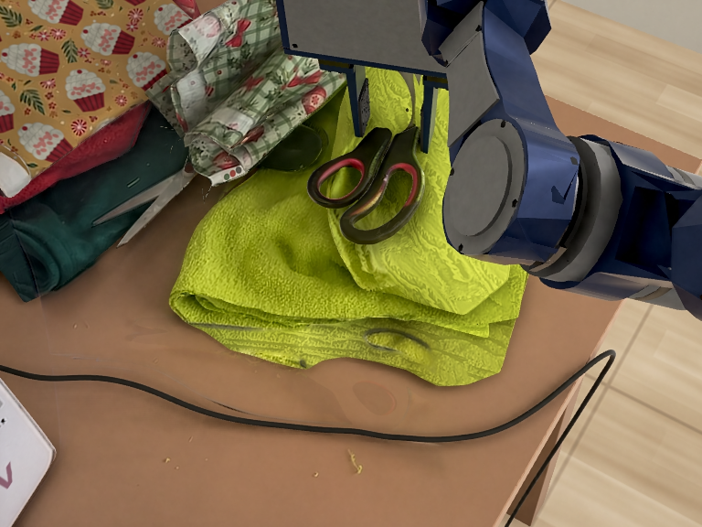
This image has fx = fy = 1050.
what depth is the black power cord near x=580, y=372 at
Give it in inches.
30.8
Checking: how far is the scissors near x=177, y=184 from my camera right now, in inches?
34.6
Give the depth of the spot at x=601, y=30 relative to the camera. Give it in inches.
81.0
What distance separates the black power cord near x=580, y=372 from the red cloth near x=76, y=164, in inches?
17.1
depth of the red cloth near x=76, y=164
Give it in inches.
33.8
